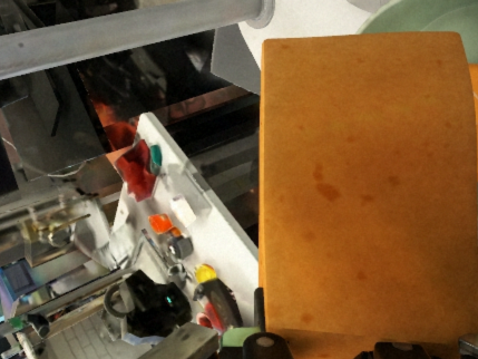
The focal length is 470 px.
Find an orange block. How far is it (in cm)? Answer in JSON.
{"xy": [358, 252], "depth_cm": 12.4}
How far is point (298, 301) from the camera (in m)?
0.122
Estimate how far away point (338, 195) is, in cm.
12.8
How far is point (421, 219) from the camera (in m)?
0.124
